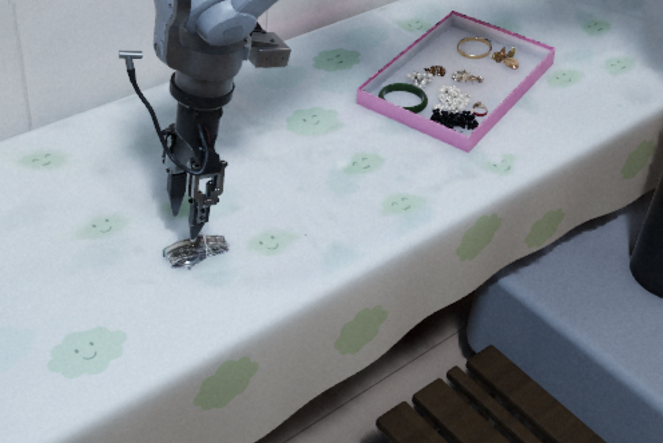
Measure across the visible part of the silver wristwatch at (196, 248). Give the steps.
Actual size ≈ 7.6 cm
Endpoints: (169, 262), (224, 236)
Apparent size = √((224 − 169)² + (262 − 236)²) = 61 px
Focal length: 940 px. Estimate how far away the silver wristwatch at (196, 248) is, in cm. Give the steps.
Distance from the camera = focal length × actual size / apparent size = 940 × 7.6 / 61 = 117.1 cm
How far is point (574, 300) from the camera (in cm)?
149.6
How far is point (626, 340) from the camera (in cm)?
143.6
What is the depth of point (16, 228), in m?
1.174
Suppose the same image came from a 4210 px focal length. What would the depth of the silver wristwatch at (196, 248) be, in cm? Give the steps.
Distance from the camera = focal length × actual size / apparent size = 4210 × 7.6 / 61 = 524.5 cm
